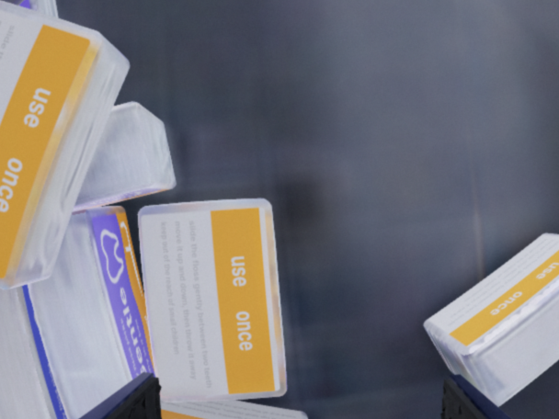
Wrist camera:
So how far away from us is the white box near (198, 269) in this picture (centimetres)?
That's 20 centimetres.

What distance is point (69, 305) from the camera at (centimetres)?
Approximately 18 centimetres.

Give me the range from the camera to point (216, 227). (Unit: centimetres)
Estimated at 20 centimetres.

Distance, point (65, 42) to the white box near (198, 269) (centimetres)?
10 centimetres

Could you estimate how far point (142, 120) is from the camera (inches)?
I'd say 7 inches.

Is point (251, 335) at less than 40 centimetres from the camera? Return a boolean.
True

